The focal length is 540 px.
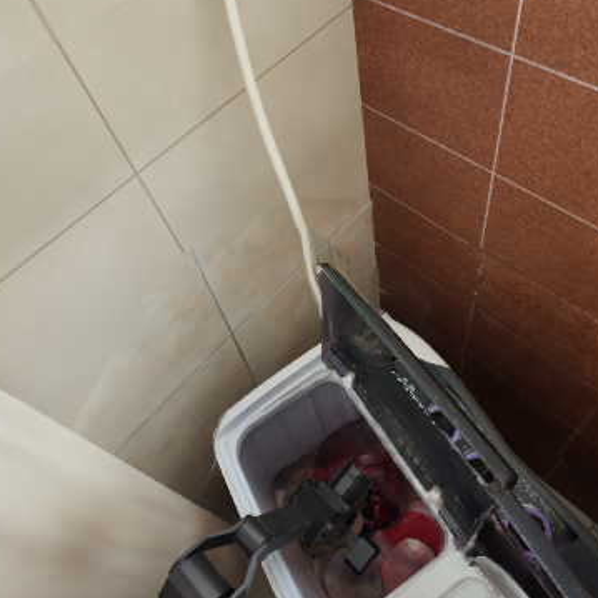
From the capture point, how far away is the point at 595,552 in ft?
2.44

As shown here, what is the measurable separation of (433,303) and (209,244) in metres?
0.67

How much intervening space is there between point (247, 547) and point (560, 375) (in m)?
0.74

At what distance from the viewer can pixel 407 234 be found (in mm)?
1191

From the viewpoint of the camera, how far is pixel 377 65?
87.3 centimetres

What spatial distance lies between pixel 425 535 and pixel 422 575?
1.073 ft

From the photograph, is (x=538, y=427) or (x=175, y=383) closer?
(x=175, y=383)

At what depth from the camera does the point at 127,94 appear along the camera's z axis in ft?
2.05

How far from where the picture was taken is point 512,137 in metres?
0.76

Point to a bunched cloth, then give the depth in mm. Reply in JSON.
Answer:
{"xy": [318, 560], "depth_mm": 1180}

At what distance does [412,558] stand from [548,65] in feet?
3.17

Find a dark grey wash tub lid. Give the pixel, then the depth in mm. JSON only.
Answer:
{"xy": [377, 373], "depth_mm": 900}

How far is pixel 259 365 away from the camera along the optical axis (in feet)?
4.06

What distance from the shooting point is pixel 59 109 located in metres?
0.58

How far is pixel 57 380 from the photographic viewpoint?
79.9 cm

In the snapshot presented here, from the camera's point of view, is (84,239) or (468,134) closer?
(84,239)

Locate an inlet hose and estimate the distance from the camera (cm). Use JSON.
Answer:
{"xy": [272, 147], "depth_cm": 68.1}

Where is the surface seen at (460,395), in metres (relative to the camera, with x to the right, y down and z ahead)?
(0.263, 0.155, 0.881)

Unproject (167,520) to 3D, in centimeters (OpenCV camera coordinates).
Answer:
(-24.6, 41.5, 107.9)
